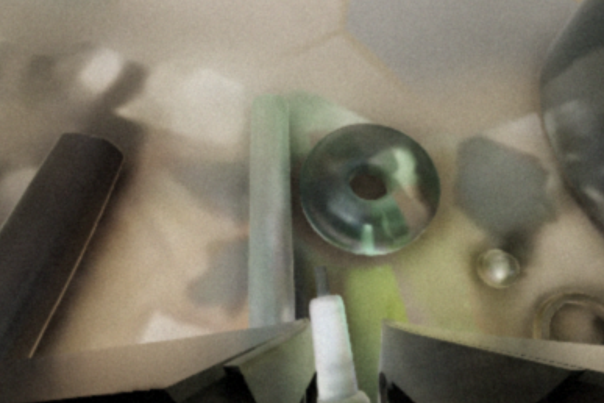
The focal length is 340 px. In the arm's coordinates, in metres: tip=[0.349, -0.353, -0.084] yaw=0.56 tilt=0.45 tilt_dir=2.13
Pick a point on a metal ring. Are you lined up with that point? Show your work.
Metal ring: pixel (543, 313)
Where the gripper would land: (339, 347)
Gap right in the image ≈ 0.059 m
Gap up in the image ≈ 0.009 m
Image right, in the arm's axes = (cos(yaw), sin(yaw)) = (cos(0.56), sin(0.56)) = (0.847, 0.531)
Image up, in the arm's axes = (-sin(yaw), cos(yaw)) = (-0.531, 0.847)
Move = gap right · image right + gap up · image up = 0.059 · (0.847, 0.531) + 0.009 · (-0.531, 0.847) = (0.045, 0.039) m
New position = tip + move = (0.349, -0.353) + (0.045, 0.039) = (0.394, -0.314) m
Distance to move = √(0.045² + 0.039²) = 0.060 m
Lined up (within 0.02 m)? 0.060 ≥ 0.02, so no
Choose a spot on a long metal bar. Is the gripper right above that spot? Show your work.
Long metal bar: pixel (266, 283)
Where the gripper would land: (339, 347)
Gap right in the image ≈ -0.020 m
Gap up in the image ≈ 0.016 m
Image right, in the arm's axes = (cos(yaw), sin(yaw)) = (cos(0.56), sin(0.56)) = (0.847, 0.531)
Image up, in the arm's axes = (-sin(yaw), cos(yaw)) = (-0.531, 0.847)
Move = gap right · image right + gap up · image up = -0.020 · (0.847, 0.531) + 0.016 · (-0.531, 0.847) = (-0.025, 0.003) m
New position = tip + move = (0.349, -0.353) + (-0.025, 0.003) = (0.324, -0.350) m
Distance to move = √((-0.025)² + 0.003²) = 0.025 m
Lined up (within 0.02 m)? 0.025 ≥ 0.02, so no
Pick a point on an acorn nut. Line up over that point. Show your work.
Acorn nut: pixel (508, 272)
Where the gripper would land: (339, 347)
Gap right in the image ≈ 0.049 m
Gap up in the image ≈ 0.020 m
Image right, in the arm's axes = (cos(yaw), sin(yaw)) = (cos(0.56), sin(0.56)) = (0.847, 0.531)
Image up, in the arm's axes = (-sin(yaw), cos(yaw)) = (-0.531, 0.847)
Move = gap right · image right + gap up · image up = 0.049 · (0.847, 0.531) + 0.020 · (-0.531, 0.847) = (0.031, 0.043) m
New position = tip + move = (0.349, -0.353) + (0.031, 0.043) = (0.380, -0.310) m
Distance to move = √(0.031² + 0.043²) = 0.053 m
Lined up already (within 0.02 m)? 0.053 ≥ 0.02, so no
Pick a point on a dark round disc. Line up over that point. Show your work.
Dark round disc: pixel (390, 146)
Where the gripper would land: (339, 347)
Gap right in the image ≈ 0.017 m
Gap up in the image ≈ 0.060 m
Image right, in the arm's axes = (cos(yaw), sin(yaw)) = (cos(0.56), sin(0.56)) = (0.847, 0.531)
Image up, in the arm's axes = (-sin(yaw), cos(yaw)) = (-0.531, 0.847)
Move = gap right · image right + gap up · image up = 0.017 · (0.847, 0.531) + 0.060 · (-0.531, 0.847) = (-0.017, 0.060) m
New position = tip + move = (0.349, -0.353) + (-0.017, 0.060) = (0.332, -0.293) m
Distance to move = √((-0.017)² + 0.060²) = 0.062 m
Lined up already (within 0.02 m)? 0.062 ≥ 0.02, so no
